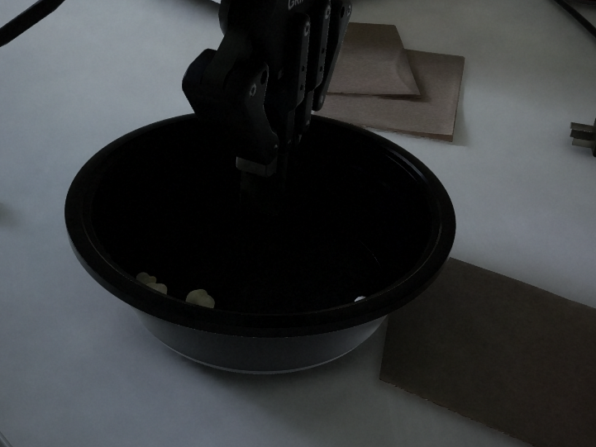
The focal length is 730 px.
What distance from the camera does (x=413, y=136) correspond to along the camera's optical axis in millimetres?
523

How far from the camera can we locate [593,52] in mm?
690

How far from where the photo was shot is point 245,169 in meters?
0.346

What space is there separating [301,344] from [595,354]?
0.494 ft

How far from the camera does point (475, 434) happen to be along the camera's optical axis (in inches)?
12.07

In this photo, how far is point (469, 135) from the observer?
20.86 inches

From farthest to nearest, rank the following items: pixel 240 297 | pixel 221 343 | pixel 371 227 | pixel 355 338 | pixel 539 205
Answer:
pixel 539 205
pixel 371 227
pixel 240 297
pixel 355 338
pixel 221 343

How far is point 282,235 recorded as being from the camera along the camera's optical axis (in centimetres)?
40.6

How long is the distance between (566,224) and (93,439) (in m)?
0.302

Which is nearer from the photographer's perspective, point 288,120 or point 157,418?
point 157,418

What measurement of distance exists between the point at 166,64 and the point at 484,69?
0.275 m

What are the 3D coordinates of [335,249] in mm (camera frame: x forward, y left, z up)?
(399, -21, -14)

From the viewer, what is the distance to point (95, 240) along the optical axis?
314 mm

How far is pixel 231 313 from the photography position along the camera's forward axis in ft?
0.912

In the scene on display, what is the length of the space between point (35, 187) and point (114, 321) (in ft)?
0.426

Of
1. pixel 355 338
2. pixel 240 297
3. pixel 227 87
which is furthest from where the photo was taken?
pixel 240 297

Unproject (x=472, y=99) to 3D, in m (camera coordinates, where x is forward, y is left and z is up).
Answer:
(0.582, -0.141, 0.101)

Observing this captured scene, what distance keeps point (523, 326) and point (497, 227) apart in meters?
0.090

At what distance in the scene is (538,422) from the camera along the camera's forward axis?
1.019 ft

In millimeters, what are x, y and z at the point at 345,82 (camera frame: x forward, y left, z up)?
(581, -39, 114)

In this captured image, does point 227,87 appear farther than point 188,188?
No

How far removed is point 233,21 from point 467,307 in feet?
0.609

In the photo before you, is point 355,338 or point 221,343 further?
point 355,338
